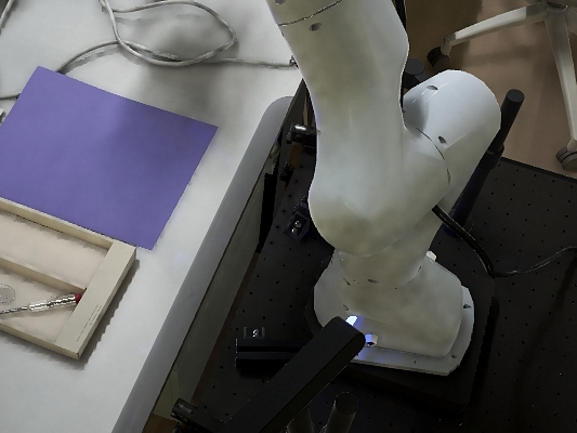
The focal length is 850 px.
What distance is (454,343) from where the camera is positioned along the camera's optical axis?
114.9cm

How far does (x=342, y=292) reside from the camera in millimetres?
1083

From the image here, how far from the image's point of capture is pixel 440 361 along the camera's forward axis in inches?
44.70

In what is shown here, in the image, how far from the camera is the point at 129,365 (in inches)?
46.41

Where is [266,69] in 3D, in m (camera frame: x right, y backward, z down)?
(-0.038, -1.503, -0.259)

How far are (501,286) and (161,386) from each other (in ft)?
1.684

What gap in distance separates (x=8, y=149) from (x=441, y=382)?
763mm

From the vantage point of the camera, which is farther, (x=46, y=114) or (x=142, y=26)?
(x=142, y=26)

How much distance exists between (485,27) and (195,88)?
4.135 feet

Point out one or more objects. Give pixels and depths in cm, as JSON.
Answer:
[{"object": "clear screwdriver", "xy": [61, 302], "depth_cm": 120.4}, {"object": "cream divided box", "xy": [60, 262], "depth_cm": 125.7}, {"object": "clear plastic spoon", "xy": [4, 294], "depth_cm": 121.7}, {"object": "light grey cable", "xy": [84, 51], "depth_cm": 146.8}, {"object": "purple sheet", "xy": [95, 133], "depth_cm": 139.2}]

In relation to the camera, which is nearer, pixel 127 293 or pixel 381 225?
pixel 381 225

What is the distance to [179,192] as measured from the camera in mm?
1341

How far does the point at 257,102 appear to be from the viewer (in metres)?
1.460

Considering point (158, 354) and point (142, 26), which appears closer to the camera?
point (158, 354)

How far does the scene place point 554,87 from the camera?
253.4cm

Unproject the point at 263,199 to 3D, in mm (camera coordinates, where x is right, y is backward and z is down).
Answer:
(-57, -1935, -38)

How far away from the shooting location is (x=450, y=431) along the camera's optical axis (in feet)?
3.702

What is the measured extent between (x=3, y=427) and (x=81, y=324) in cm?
16.5
